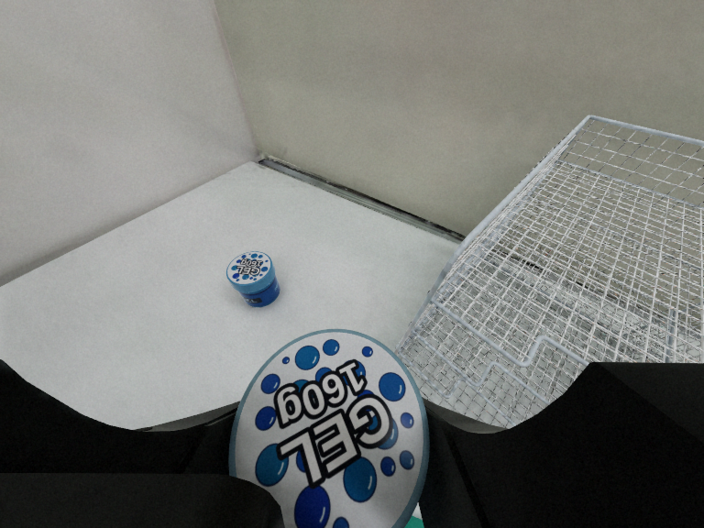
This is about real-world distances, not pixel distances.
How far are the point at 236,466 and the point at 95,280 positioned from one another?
54.7cm

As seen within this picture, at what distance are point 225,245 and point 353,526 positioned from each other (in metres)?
0.50

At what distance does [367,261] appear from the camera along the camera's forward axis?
17.80 inches

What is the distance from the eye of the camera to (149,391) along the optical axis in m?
0.30

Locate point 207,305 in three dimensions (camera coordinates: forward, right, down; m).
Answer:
(0.385, -0.242, 0.070)

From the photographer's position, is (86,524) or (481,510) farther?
(481,510)

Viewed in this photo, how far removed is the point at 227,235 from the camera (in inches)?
19.43

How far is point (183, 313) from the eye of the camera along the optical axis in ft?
1.23

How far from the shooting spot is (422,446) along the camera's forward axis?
0.07 m

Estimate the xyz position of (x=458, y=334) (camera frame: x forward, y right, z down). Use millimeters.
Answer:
(360, 167, 110)

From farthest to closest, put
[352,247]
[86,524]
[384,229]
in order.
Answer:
[384,229]
[352,247]
[86,524]

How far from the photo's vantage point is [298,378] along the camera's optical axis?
87 mm

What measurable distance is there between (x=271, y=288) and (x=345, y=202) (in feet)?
1.00

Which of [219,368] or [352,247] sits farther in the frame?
[352,247]

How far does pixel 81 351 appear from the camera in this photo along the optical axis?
335mm

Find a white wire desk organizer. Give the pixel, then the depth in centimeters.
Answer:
[467,259], 18.6 centimeters

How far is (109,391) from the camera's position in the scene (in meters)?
0.30

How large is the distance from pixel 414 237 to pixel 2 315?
720mm
